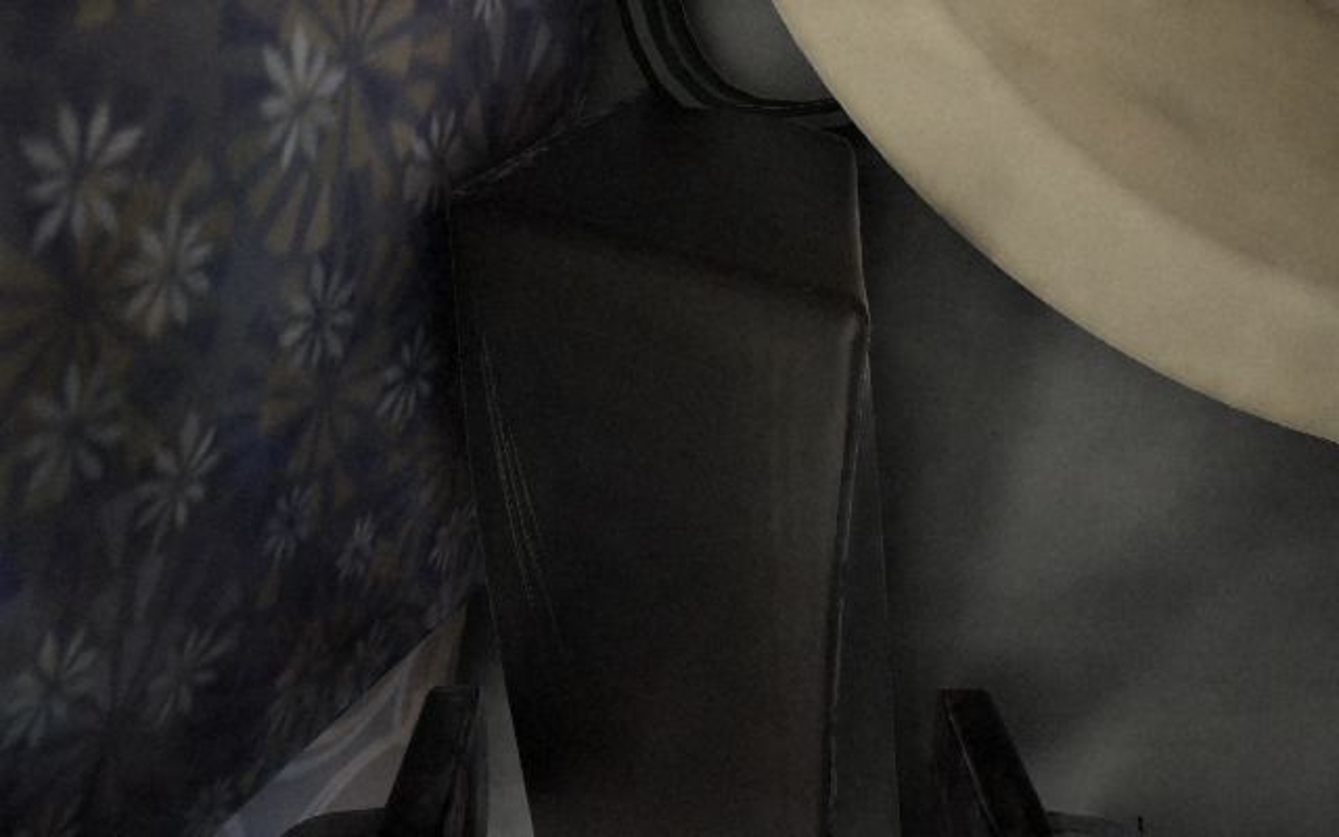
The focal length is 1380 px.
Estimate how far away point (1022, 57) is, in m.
0.13
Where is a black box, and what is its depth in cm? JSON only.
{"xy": [620, 442], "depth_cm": 14.2}
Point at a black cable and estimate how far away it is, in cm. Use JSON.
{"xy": [653, 47], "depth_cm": 16.8}
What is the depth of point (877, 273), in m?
0.18
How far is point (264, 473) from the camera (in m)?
0.14
